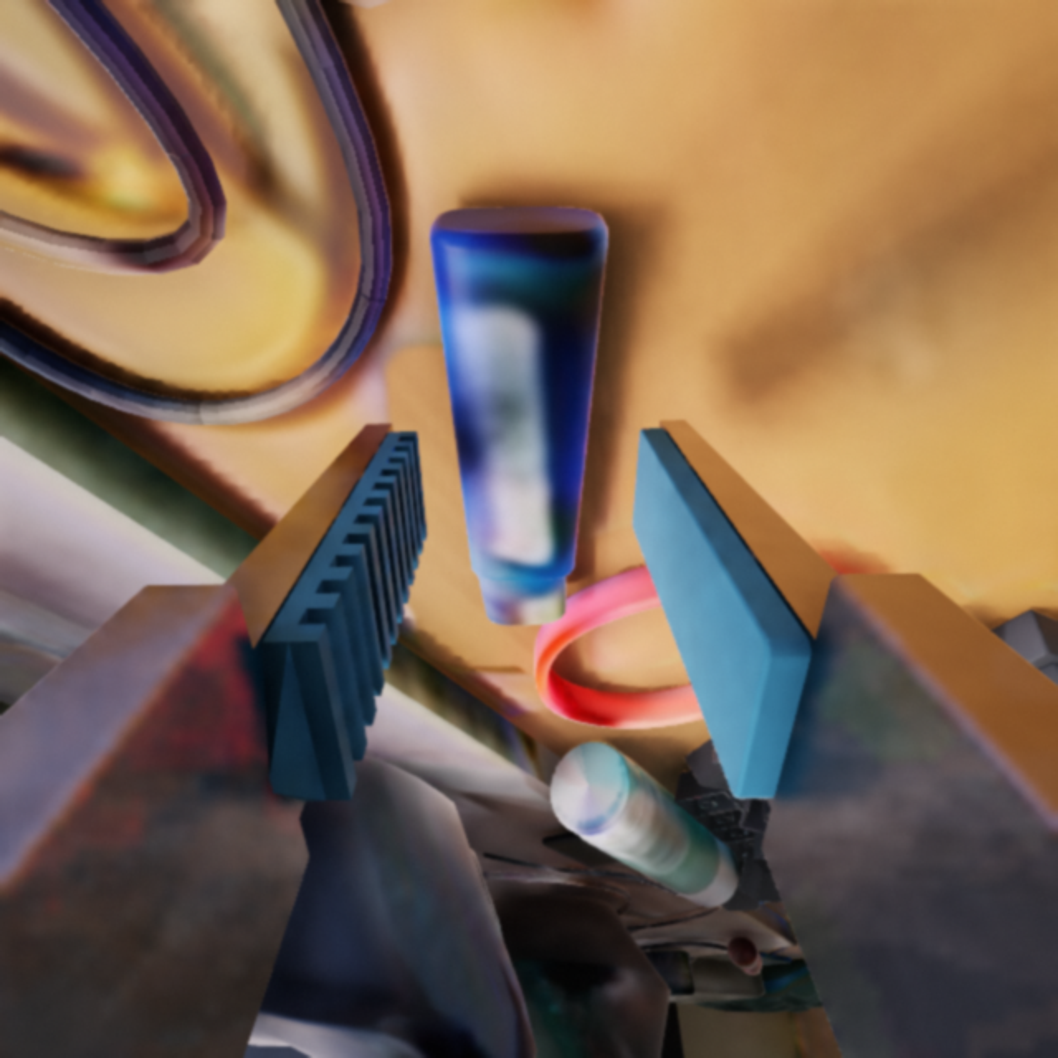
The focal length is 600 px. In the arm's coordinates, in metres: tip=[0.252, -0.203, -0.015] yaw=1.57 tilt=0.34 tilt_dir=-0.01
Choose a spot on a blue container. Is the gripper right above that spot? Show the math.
Blue container: at (519, 526)
Going straight down, the gripper lands at: (526, 458)
Error right in the picture: about -0.001 m
Error up in the picture: about -0.015 m
Picture right, in the arm's axes = (cos(yaw), sin(yaw)) = (cos(1.57), sin(1.57)) = (0.001, 1.000)
Picture up, in the arm's axes = (-sin(yaw), cos(yaw)) = (-1.000, 0.001)
Move = error right * picture right + error up * picture up = -0.001 * (0.001, 1.000) + (-0.015) * (-1.000, 0.001) = (0.015, -0.001) m
New position = tip + move = (0.252, -0.203) + (0.015, -0.001) = (0.267, -0.204) m
Distance to move = sqrt(0.015^2 + (-0.001)^2) = 0.015 m
Lined up (within 0.02 m)? 0.015 < 0.02, so yes
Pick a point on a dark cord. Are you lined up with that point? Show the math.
Dark cord: at (275, 402)
Going straight down, the gripper lands at: (526, 458)
Error right in the picture: about -0.038 m
Error up in the picture: about 0.006 m
Picture right, in the arm's axes = (cos(yaw), sin(yaw)) = (cos(1.57), sin(1.57)) = (0.001, 1.000)
Picture up, in the arm's axes = (-sin(yaw), cos(yaw)) = (-1.000, 0.001)
Move = error right * picture right + error up * picture up = -0.038 * (0.001, 1.000) + 0.006 * (-1.000, 0.001) = (-0.006, -0.038) m
New position = tip + move = (0.252, -0.203) + (-0.006, -0.038) = (0.246, -0.241) m
Distance to move = sqrt((-0.006)^2 + (-0.038)^2) = 0.038 m
Lined up (within 0.02 m)? 0.038 >= 0.02, so no
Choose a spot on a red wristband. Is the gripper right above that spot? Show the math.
Red wristband: at (607, 711)
Going straight down, the gripper lands at: (526, 458)
Error right in the picture: about 0.021 m
Error up in the picture: about -0.092 m
Picture right, in the arm's axes = (cos(yaw), sin(yaw)) = (cos(1.57), sin(1.57)) = (0.001, 1.000)
Picture up, in the arm's axes = (-sin(yaw), cos(yaw)) = (-1.000, 0.001)
Move = error right * picture right + error up * picture up = 0.021 * (0.001, 1.000) + (-0.092) * (-1.000, 0.001) = (0.092, 0.021) m
New position = tip + move = (0.252, -0.203) + (0.092, 0.021) = (0.344, -0.182) m
Distance to move = sqrt(0.092^2 + 0.021^2) = 0.094 m
Lined up (within 0.02 m)? 0.094 >= 0.02, so no
